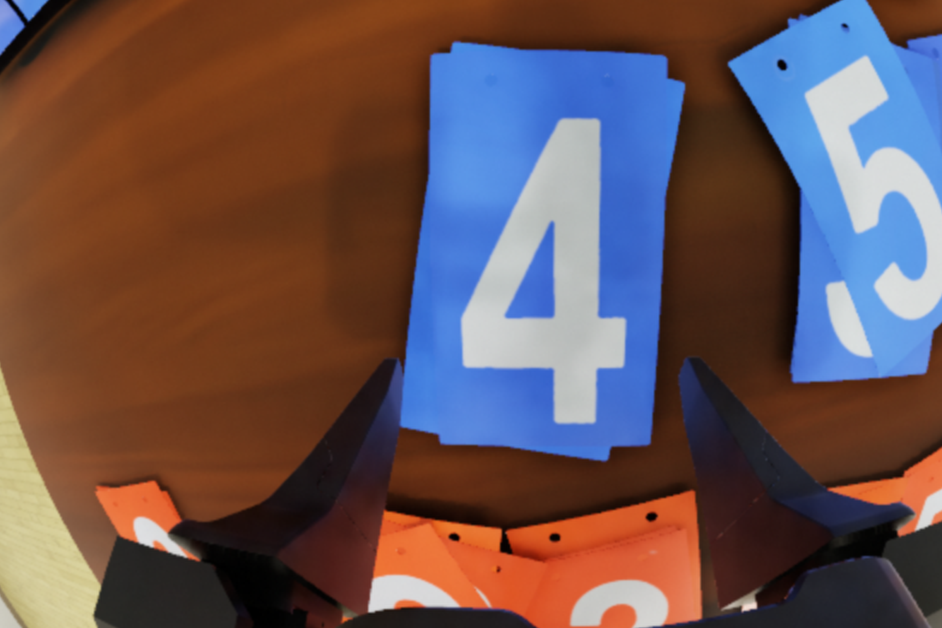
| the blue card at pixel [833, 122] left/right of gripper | Right |
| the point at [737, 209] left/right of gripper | Right |
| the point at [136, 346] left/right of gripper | Left |
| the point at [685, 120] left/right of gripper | Right |
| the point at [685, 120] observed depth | 143 millimeters |
